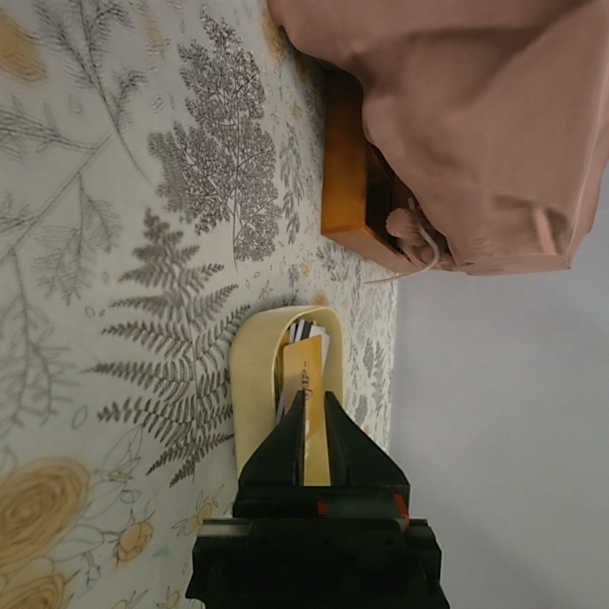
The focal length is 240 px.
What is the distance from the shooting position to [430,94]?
151 millimetres

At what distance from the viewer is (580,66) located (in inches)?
4.82

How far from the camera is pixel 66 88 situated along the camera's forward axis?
0.100 meters

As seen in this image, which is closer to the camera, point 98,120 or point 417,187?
point 98,120

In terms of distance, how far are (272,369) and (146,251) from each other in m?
0.094

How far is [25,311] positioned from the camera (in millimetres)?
93

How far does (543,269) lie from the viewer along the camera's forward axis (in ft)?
0.702

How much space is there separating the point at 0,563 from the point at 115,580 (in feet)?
0.180

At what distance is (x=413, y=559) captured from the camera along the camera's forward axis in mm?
76

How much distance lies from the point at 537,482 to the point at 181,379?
676mm

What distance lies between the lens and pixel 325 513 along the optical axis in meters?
0.083

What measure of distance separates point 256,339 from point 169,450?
8.0 cm

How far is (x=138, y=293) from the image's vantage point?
12.5cm

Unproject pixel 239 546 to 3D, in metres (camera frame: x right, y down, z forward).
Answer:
(-0.021, 0.077, 0.078)

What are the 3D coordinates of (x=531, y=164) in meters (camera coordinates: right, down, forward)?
(0.136, -0.084, 0.147)

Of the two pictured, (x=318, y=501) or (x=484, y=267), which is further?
(x=484, y=267)

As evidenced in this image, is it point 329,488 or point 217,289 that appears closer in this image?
point 329,488
